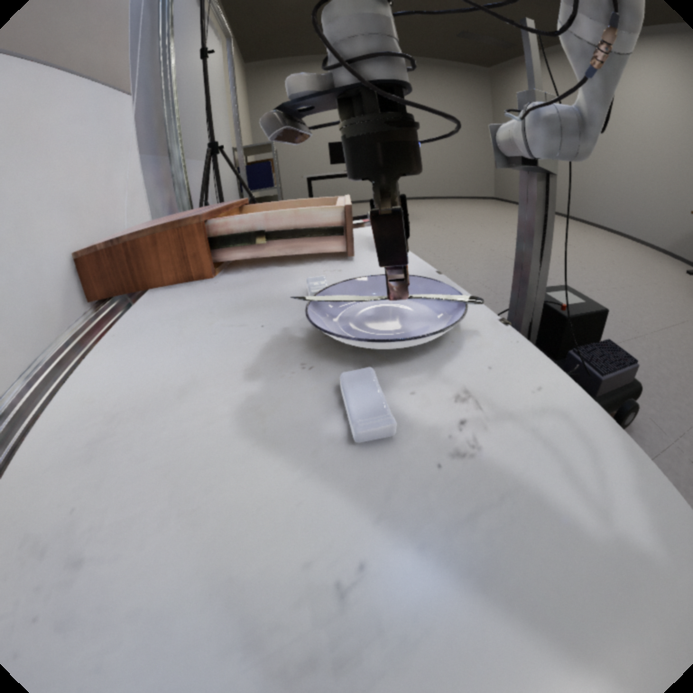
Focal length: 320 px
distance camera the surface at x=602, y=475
The camera sees the surface at x=602, y=475 at a depth of 7 inches.

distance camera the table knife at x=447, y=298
The camera sees the table knife at x=447, y=298 at a depth of 13 inches.

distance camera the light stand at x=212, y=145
The camera sees the light stand at x=212, y=145 at a depth of 41 inches.

